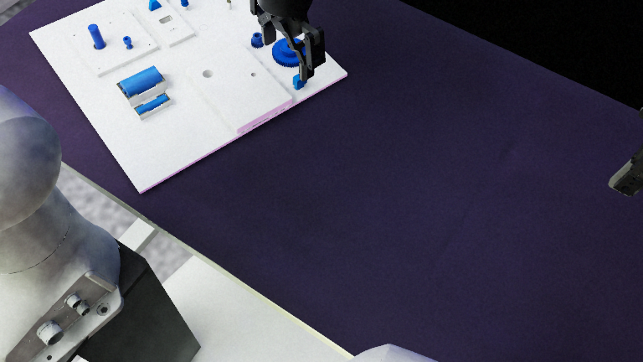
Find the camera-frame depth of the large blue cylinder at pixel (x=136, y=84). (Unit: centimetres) Around 80.6cm
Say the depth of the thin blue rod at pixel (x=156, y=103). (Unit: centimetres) Around 81.0cm
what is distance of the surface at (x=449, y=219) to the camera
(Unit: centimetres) Around 75.6cm
